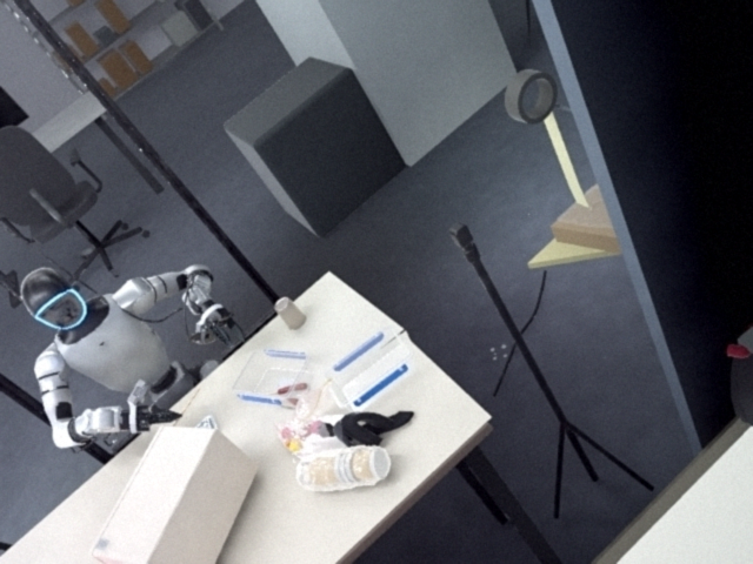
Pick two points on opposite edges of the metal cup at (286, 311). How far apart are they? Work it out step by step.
Physical size: about 9.4 cm
Endpoints: (277, 302), (301, 326)
Apparent size = sqrt((301 - 277)^2 + (326 - 302)^2) = 34 px
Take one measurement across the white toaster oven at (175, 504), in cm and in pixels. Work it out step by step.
Physical size: about 24.0 cm
Endpoints: (129, 479), (228, 534)
Apparent size = sqrt((228 - 129)^2 + (534 - 479)^2) = 113 px
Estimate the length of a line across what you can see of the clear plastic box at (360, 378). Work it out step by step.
Physical size: about 20.1 cm
Endpoints: (334, 398), (407, 344)
Apparent size = sqrt((407 - 334)^2 + (398 - 344)^2) = 91 px
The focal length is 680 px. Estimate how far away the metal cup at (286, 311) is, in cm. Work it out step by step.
Depth = focal length * physical size / apparent size = 680 * 9.4 / 34 = 188.0 cm
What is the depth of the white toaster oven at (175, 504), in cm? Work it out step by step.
Depth = focal length * physical size / apparent size = 680 * 24.0 / 113 = 144.4 cm
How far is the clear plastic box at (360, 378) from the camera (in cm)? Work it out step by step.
Depth = focal length * physical size / apparent size = 680 * 20.1 / 91 = 150.2 cm
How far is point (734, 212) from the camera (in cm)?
146.7
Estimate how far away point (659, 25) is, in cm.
115.2
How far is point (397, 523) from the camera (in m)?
2.20
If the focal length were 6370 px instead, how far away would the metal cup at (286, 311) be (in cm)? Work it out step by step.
Depth = focal length * physical size / apparent size = 6370 * 9.4 / 34 = 1761.1 cm
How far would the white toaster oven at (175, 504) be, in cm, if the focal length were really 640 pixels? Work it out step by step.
Depth = focal length * physical size / apparent size = 640 * 24.0 / 113 = 135.9 cm
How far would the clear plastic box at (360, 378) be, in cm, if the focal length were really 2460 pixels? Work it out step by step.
Depth = focal length * physical size / apparent size = 2460 * 20.1 / 91 = 543.4 cm
